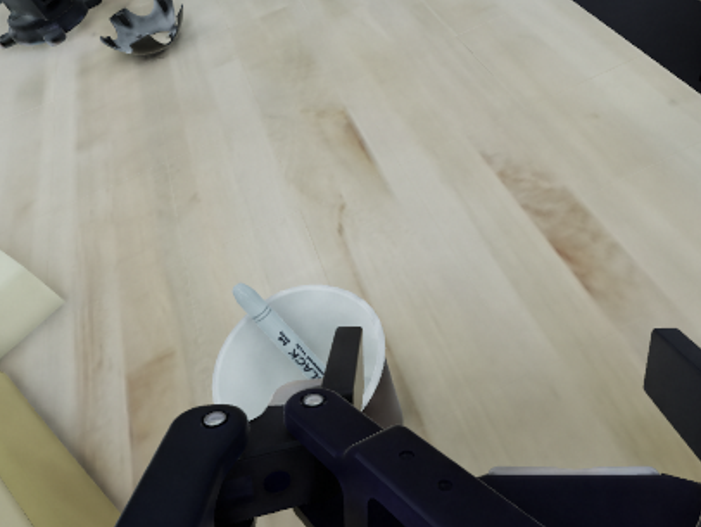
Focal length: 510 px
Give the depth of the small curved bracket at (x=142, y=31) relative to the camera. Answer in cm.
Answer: 75.8 cm
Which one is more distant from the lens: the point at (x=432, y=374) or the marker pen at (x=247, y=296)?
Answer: the point at (x=432, y=374)
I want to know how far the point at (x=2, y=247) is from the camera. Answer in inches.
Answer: 22.4 in
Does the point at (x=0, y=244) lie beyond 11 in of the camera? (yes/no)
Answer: yes
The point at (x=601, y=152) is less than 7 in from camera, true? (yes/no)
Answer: no
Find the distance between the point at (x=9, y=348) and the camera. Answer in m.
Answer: 0.480 m
